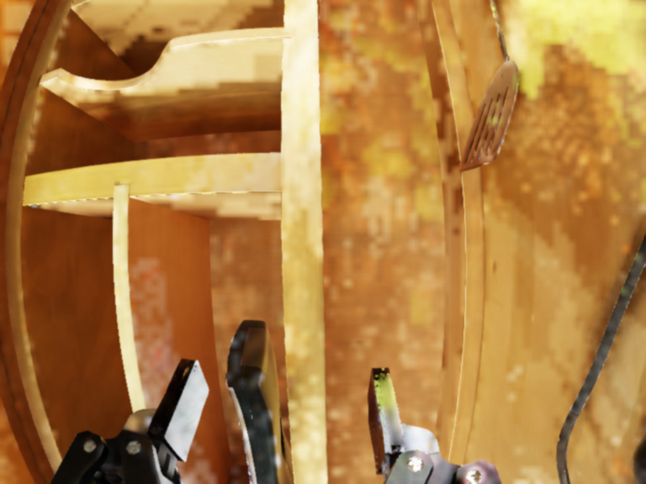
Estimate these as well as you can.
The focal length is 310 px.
In camera coordinates, the spatula located at (494, 118) has a depth of 181 mm.
From the camera's viewpoint, the farther of the spot at (537, 438) and the spot at (259, 249) is the spot at (259, 249).
For the spot at (571, 146) versus the spot at (405, 240), the deeper object is the spot at (405, 240).
The spot at (347, 234) lies at roughly 273 mm from the camera.
Relative to the camera, the spot at (366, 306) sits at a depth of 273 mm.
The depth of the spot at (368, 35) is 278 mm.
